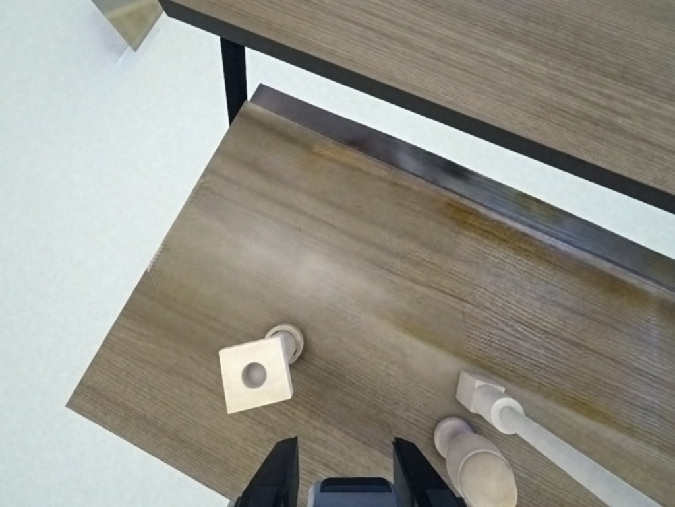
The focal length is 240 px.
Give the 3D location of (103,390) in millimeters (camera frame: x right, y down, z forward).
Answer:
(-255, 149, 263)

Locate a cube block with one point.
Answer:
[470, 381]

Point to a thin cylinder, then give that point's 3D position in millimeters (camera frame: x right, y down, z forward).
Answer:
(559, 455), at (138, 125, 150)

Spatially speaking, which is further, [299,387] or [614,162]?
[299,387]

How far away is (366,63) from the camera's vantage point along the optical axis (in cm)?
16.7

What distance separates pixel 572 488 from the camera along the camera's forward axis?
0.815 feet

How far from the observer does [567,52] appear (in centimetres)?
16.8

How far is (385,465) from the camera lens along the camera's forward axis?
25.2 centimetres

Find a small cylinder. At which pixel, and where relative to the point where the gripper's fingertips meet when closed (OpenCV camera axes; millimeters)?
[489,403], offset (127, 15, 74)

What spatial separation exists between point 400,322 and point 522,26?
0.266 metres

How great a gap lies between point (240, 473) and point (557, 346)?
0.369 m

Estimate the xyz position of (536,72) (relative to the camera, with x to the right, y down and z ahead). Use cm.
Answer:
(13.7, -12.4, 16.6)

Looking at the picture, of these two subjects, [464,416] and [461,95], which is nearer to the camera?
[461,95]

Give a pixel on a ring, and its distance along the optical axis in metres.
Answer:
(284, 327), 0.257 metres

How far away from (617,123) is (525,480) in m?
0.333

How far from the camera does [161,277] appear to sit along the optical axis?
0.280m

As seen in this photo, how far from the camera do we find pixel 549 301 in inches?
10.85

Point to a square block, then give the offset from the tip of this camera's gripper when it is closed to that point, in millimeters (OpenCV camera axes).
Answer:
[272,348], offset (-51, -46, 38)

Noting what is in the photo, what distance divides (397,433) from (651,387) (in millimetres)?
281

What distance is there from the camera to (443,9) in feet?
0.568

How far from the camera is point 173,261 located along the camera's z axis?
283 mm

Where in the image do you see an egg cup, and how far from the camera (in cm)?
[451, 447], 21.7 cm
